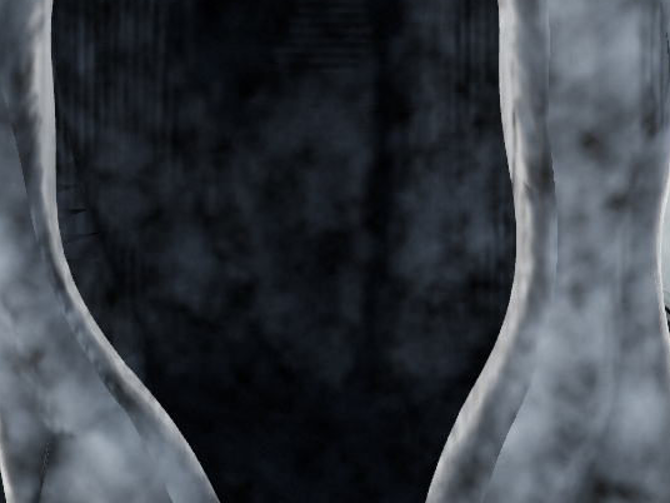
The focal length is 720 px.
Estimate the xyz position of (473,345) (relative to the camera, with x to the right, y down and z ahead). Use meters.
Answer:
(0.024, 0.016, 0.132)

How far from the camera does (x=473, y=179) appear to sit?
12.1cm

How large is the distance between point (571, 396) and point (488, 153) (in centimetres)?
5.8

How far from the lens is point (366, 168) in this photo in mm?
119

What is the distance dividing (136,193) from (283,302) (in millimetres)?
32

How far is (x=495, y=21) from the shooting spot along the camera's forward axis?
0.114m

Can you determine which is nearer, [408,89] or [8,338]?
[8,338]

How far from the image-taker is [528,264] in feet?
0.239

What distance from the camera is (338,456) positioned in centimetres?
13.6

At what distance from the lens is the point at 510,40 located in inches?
2.49

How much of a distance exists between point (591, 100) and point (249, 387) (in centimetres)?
8.9

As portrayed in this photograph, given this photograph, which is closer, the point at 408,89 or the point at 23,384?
the point at 23,384

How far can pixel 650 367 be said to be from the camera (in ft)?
0.236

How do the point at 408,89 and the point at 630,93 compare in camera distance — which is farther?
the point at 408,89

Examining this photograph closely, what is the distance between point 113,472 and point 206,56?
67 mm

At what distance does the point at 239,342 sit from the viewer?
129 millimetres

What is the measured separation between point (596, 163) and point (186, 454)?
0.161 feet

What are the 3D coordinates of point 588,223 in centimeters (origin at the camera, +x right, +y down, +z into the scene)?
(2.3, -0.3, 6.7)

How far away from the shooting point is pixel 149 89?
0.377 ft

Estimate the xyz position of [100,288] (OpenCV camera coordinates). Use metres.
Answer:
(-0.041, 0.006, 0.123)

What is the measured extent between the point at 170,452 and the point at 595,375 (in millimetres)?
42
